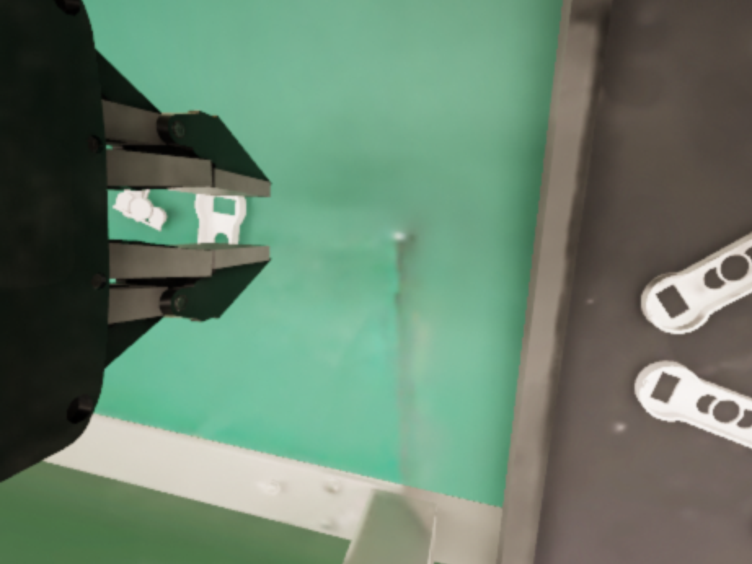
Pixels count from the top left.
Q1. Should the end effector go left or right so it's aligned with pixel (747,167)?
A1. That's right.

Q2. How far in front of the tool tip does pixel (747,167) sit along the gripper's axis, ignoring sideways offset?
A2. About 1.5 cm, forward only.

